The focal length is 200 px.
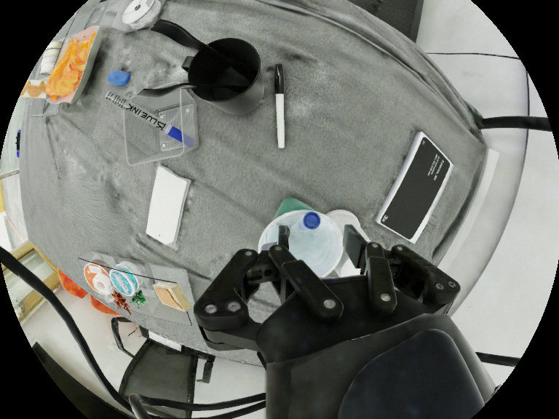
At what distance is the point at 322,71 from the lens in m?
0.255

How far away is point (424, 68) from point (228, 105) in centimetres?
37.5

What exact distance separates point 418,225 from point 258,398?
0.394 meters

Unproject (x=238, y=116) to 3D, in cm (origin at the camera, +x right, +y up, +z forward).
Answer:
(-6.4, 14.5, 27.5)

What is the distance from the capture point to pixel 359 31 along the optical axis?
0.222 meters

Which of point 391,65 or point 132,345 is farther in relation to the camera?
point 132,345

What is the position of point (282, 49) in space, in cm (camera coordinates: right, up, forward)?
(0.5, 25.7, 24.1)

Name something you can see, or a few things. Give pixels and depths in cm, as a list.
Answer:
- tan rectangular block (174,291): 28.6 cm
- flat rectangular box (424,175): 29.5 cm
- blue ink marker (157,121): 22.2 cm
- white flat rectangle (163,226): 32.0 cm

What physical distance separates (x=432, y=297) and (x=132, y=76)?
498 millimetres

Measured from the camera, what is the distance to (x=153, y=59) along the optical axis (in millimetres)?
229

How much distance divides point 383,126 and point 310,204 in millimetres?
191

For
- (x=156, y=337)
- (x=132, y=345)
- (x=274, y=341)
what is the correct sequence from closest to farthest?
(x=274, y=341) < (x=156, y=337) < (x=132, y=345)

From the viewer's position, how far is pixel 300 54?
0.800 feet

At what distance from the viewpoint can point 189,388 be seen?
2.233ft

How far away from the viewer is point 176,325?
430 mm

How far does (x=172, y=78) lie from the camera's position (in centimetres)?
24.8

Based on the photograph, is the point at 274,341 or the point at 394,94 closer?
the point at 274,341

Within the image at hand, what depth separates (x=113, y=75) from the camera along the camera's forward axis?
0.218 m
